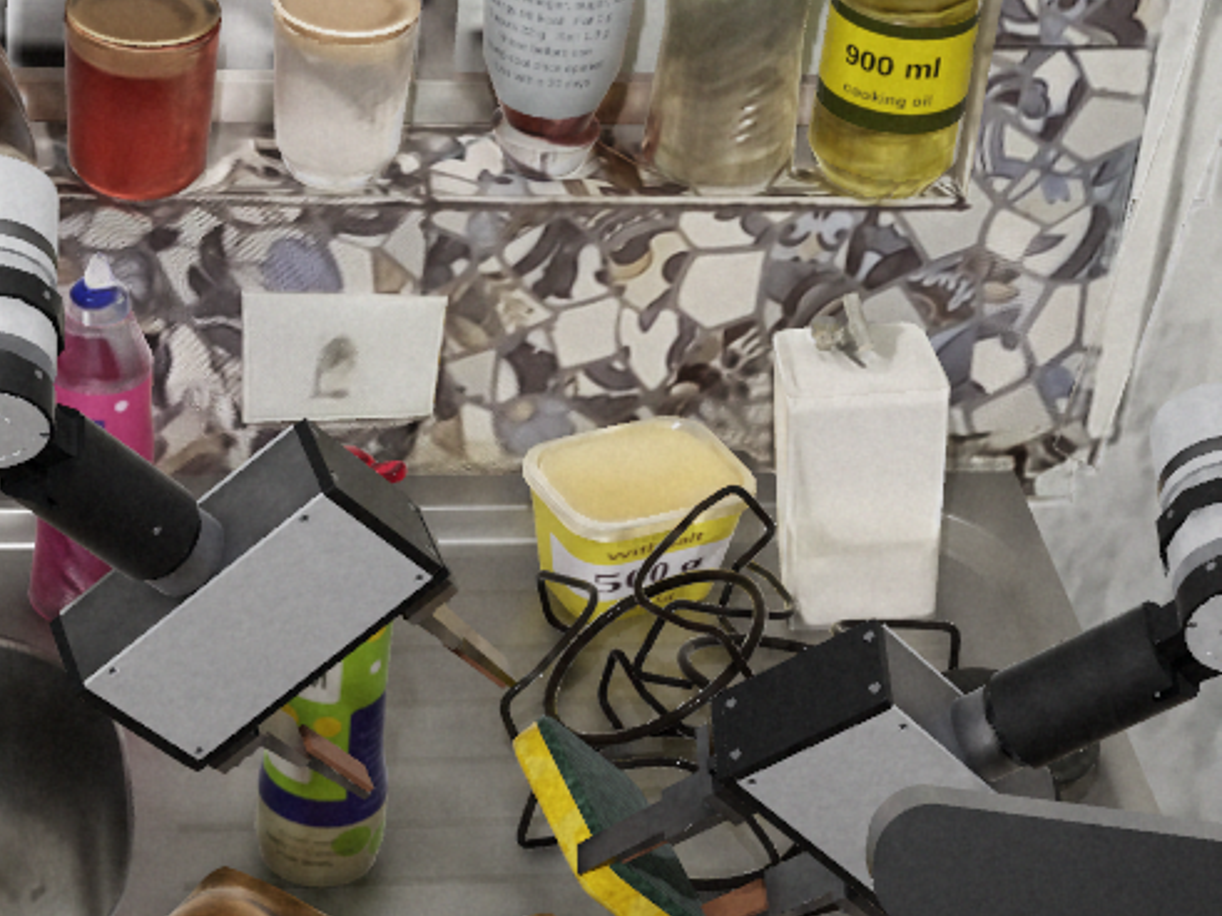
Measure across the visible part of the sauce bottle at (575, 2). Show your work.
Real size ≈ 8.3 cm
Opposite edges: (483, 2), (634, 2)
Size in pixels = 634 - 483 = 151 px
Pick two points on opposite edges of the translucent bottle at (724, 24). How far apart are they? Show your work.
Real size ≈ 7.8 cm
Opposite edges: (664, 17), (803, 35)
Size in pixels = √((803 - 664)² + (35 - 17)²) = 140 px
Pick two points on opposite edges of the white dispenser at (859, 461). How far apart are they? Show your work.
Real size ≈ 9.6 cm
Opposite edges: (777, 461), (945, 461)
Size in pixels = 945 - 777 = 168 px
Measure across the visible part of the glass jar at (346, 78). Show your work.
Real size ≈ 7.5 cm
Opposite edges: (274, 78), (410, 78)
Size in pixels = 410 - 274 = 136 px
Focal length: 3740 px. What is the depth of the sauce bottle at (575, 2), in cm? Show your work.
Distance from the camera = focal length × real size / size in pixels = 3740 × 8.3 / 151 = 205.6 cm
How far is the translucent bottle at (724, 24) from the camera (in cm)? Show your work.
Distance from the camera = focal length × real size / size in pixels = 3740 × 7.8 / 140 = 208.4 cm
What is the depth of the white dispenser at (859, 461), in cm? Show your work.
Distance from the camera = focal length × real size / size in pixels = 3740 × 9.6 / 168 = 213.7 cm
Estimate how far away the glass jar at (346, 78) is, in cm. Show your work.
Distance from the camera = focal length × real size / size in pixels = 3740 × 7.5 / 136 = 206.2 cm
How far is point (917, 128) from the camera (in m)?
2.087
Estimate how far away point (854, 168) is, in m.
2.106
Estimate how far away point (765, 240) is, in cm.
213.2
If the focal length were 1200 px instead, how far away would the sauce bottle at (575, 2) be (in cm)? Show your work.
Distance from the camera = focal length × real size / size in pixels = 1200 × 8.3 / 151 = 66.0 cm
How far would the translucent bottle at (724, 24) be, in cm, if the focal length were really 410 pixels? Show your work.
Distance from the camera = focal length × real size / size in pixels = 410 × 7.8 / 140 = 22.8 cm
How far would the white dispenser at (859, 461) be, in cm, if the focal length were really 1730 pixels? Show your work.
Distance from the camera = focal length × real size / size in pixels = 1730 × 9.6 / 168 = 98.9 cm
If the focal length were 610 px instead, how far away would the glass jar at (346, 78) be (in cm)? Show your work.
Distance from the camera = focal length × real size / size in pixels = 610 × 7.5 / 136 = 33.6 cm
